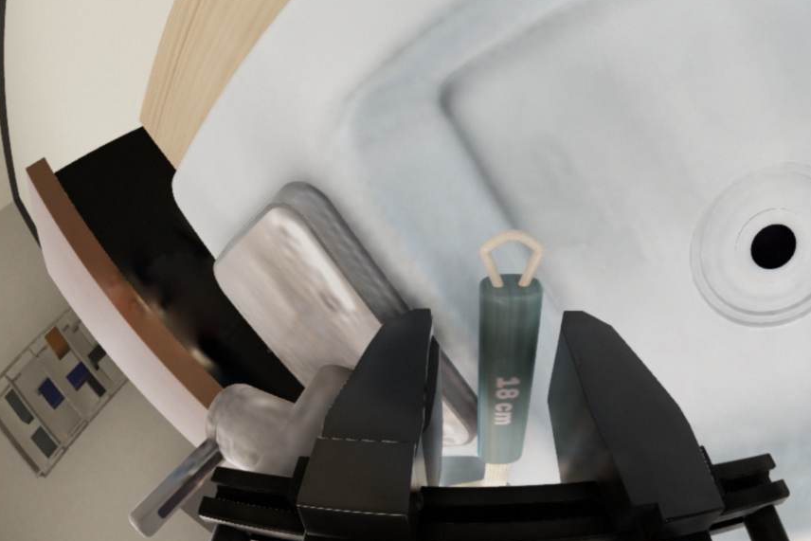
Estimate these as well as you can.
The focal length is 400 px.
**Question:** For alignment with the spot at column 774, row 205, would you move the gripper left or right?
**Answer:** right

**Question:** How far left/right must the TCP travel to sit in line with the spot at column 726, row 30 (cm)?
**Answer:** 6.5 to the right

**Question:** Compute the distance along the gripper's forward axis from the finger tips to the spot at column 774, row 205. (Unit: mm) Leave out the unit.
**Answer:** 35

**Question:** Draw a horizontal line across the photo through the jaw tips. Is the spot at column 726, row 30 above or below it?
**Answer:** above

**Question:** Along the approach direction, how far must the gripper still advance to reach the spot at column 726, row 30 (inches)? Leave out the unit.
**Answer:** 1.4

